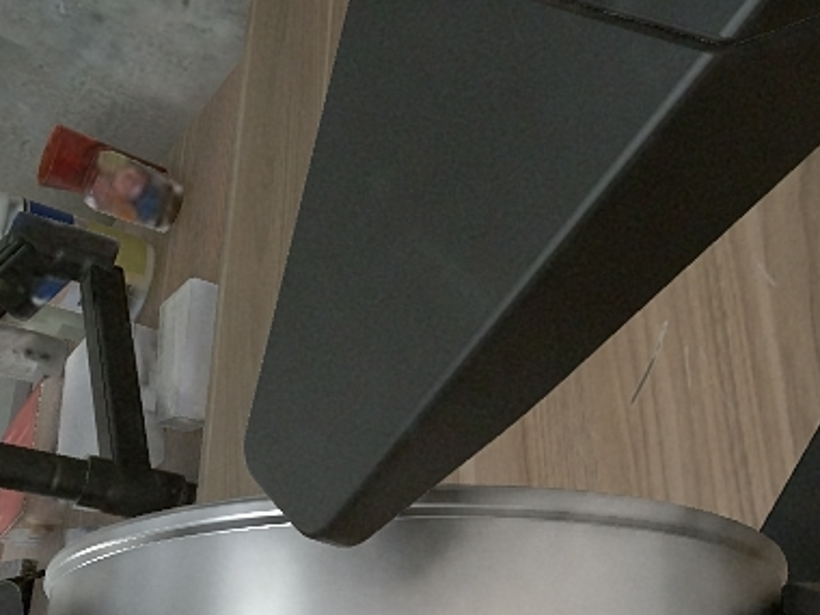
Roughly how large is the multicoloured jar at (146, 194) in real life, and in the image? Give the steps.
Actual span ≈ 10.9 cm
Opposite edges: (86, 175), (180, 206)
Span in pixels = √((180 - 86)² + (206 - 175)²) = 99 px
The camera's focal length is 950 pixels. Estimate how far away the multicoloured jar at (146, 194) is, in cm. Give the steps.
Depth = focal length × actual span / span in pixels = 950 × 10.9 / 99 = 104.6 cm
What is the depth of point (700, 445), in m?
0.369
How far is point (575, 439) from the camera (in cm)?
42.7
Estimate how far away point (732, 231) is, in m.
0.382
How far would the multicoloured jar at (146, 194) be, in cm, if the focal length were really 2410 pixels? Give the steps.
Depth = focal length × actual span / span in pixels = 2410 × 10.9 / 99 = 265.3 cm
